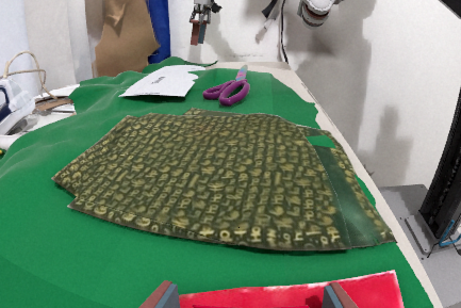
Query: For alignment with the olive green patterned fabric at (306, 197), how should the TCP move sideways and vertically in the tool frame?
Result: Go 4.4 cm to the right and 3.8 cm up.
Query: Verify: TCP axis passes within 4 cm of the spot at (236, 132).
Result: no
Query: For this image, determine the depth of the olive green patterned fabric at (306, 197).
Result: Roughly 19.8 cm.
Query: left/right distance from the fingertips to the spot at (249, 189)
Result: 0.3 cm to the left to line up with the spot at (249, 189).
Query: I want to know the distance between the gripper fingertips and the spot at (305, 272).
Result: It's 4.7 cm.
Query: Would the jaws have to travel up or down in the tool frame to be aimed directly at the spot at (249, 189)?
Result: In the end effector's frame, pointing straight at the spot at (249, 189) requires the gripper to move up.
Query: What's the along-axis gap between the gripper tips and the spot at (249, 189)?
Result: Close to 9.4 cm.
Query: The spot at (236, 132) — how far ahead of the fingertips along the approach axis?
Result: It's 19.0 cm.
